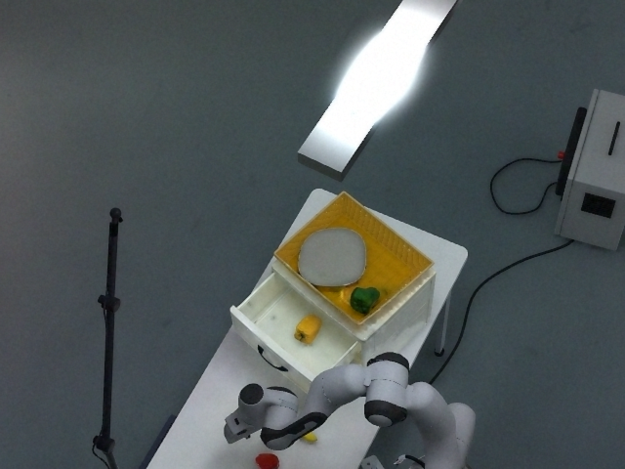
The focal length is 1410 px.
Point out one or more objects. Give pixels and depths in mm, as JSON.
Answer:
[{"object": "control box", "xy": [601, 153], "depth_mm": 5486}, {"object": "grey plate", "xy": [324, 252], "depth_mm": 4523}, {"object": "yellow bell pepper", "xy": [304, 331], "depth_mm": 4511}, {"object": "green bell pepper", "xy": [364, 297], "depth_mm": 4356}]

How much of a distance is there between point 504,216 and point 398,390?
6.822 ft

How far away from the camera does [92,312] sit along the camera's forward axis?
5.67 meters

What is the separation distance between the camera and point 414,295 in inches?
176.07

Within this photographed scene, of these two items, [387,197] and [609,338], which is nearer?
[609,338]

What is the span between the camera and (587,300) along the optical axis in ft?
18.56

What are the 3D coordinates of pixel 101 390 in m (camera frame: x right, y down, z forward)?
(-0.822, 0.606, 5.491)

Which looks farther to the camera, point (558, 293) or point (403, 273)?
point (558, 293)

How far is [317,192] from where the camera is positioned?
5.06 metres

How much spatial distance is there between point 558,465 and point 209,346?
1.42 meters

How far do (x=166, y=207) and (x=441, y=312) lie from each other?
4.448 feet

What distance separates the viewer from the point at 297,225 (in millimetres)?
4987

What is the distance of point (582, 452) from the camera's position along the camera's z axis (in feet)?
17.45

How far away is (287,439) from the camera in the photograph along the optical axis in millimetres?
4123

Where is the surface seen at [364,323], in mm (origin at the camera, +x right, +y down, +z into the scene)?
(163, 279, 4405)

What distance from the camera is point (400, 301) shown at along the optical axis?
4.44 meters

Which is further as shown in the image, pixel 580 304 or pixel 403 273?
pixel 580 304

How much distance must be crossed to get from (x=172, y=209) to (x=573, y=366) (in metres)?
1.77
